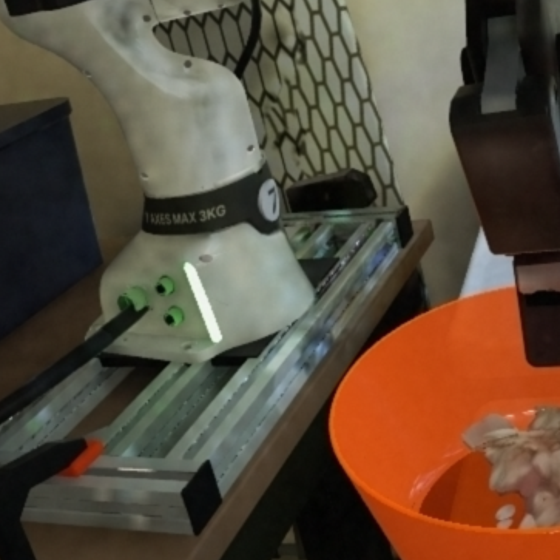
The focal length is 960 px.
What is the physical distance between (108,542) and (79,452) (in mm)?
69

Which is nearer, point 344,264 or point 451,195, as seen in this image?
point 344,264

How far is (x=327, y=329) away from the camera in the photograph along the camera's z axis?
907mm

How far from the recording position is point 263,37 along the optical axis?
131.5 cm

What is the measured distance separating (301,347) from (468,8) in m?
0.59

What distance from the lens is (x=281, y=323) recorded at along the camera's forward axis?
86.2cm

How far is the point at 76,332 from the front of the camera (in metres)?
1.07

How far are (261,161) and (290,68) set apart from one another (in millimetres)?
509

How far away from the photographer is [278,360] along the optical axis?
2.674 feet

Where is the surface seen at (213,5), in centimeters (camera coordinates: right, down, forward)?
(-5.5, -22.8, 78.9)

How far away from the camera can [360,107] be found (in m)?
1.31

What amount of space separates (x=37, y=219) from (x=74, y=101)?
0.45 m

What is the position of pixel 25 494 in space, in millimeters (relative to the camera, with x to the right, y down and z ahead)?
(-174, 146, 683)

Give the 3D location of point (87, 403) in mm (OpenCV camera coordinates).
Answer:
(-173, 111, 892)

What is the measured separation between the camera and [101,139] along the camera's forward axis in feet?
5.10

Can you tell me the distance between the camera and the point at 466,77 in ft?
0.94

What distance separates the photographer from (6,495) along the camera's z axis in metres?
0.67

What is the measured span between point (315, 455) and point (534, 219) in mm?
615

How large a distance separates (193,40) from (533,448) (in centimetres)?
113.9
